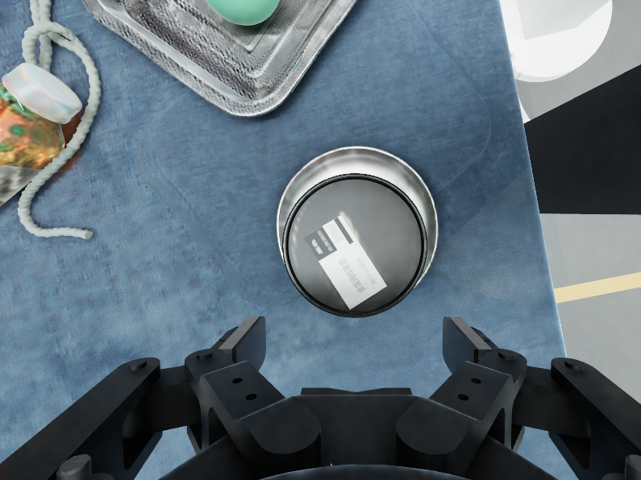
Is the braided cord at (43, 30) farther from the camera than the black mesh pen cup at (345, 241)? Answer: Yes.
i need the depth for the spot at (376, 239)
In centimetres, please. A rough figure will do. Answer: ~17cm.
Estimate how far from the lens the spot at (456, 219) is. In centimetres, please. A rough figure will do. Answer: ~26cm.
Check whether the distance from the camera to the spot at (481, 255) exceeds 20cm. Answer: Yes.
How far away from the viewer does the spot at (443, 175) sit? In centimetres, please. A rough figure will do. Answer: ~26cm.
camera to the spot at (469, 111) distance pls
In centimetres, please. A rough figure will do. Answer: ~25cm.
